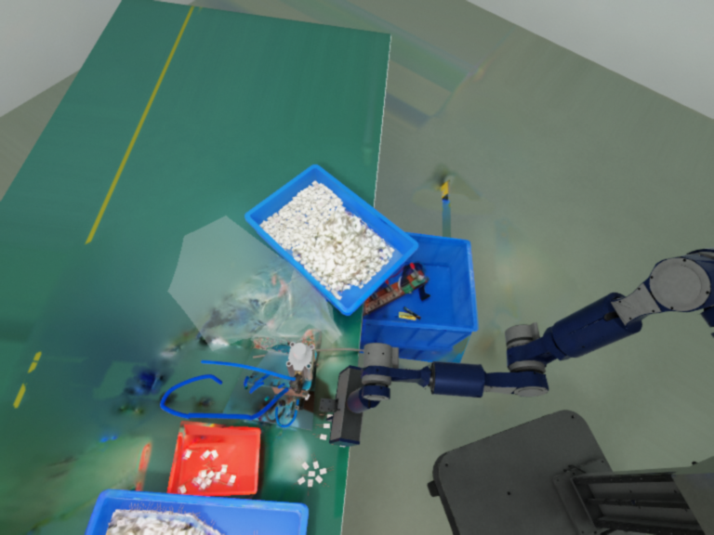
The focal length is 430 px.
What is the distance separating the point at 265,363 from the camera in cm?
94.3

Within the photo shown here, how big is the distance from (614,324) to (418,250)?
112.5 centimetres

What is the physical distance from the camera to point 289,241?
127.6 cm

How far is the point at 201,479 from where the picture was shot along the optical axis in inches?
38.34

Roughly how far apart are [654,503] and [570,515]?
35.3cm

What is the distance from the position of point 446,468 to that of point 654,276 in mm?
1007

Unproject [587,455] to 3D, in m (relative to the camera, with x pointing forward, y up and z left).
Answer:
(1.413, -0.619, -0.757)

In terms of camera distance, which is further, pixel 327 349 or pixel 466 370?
pixel 327 349

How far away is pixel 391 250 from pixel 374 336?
0.417 meters

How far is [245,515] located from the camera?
3.128 feet

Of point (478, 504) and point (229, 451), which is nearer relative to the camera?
point (229, 451)

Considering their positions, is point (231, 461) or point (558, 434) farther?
point (558, 434)

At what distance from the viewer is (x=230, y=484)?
97.8 centimetres

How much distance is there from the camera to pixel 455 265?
1.792 metres

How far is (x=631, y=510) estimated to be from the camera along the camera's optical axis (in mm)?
1163

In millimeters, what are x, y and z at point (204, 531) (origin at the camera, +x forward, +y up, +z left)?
(912, -562, 325)

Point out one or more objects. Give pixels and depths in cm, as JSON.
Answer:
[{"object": "red bin", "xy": [232, 453], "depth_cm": 100.8}, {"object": "blue air hose", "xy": [196, 414], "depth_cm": 80.5}, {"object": "brown electronic assembly", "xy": [413, 278], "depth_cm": 180.1}, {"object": "blue bin", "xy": [395, 239], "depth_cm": 127.7}, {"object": "clear plastic bag", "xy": [230, 291], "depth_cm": 110.7}]

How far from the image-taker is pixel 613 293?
65.3 cm
